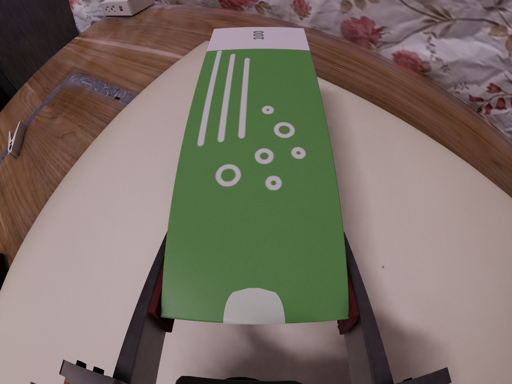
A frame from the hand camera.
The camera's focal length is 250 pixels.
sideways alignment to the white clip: left: 15 inches
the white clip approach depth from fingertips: 6 inches
